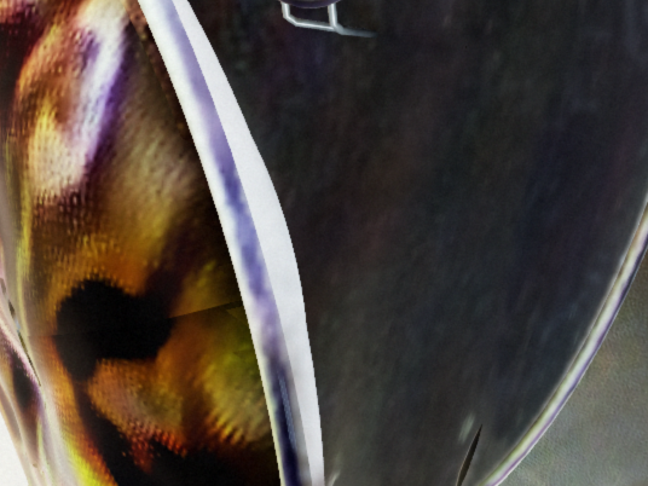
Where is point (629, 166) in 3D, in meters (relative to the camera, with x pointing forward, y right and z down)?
(0.165, 0.055, -0.014)

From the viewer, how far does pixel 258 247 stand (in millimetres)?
91

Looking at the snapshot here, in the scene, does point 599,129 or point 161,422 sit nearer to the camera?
point 161,422

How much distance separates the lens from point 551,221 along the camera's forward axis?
222mm

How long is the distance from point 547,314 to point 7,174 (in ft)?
0.385

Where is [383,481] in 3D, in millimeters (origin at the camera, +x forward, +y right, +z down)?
(242, 16, 64)

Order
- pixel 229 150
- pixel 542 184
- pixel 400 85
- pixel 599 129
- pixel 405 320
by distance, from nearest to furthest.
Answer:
pixel 229 150, pixel 599 129, pixel 542 184, pixel 405 320, pixel 400 85

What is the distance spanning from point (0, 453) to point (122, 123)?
40.9 cm

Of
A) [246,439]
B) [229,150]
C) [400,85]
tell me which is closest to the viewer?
[229,150]

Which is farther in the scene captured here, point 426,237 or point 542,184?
point 426,237

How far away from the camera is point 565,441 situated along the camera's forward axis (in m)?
0.417

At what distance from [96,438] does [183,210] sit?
0.136 feet

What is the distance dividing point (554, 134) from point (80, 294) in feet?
0.534

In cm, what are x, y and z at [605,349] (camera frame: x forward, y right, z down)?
(38.3, 11.8, 4.5)

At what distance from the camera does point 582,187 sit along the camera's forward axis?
0.205 m

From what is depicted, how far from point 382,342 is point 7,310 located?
0.174m

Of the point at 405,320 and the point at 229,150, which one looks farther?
the point at 405,320

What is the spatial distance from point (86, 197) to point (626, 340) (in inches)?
12.06

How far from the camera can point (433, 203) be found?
1.019 feet

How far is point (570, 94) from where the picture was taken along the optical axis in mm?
240

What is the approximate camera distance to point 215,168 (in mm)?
91

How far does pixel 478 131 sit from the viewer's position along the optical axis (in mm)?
299

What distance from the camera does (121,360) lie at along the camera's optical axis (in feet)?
0.380
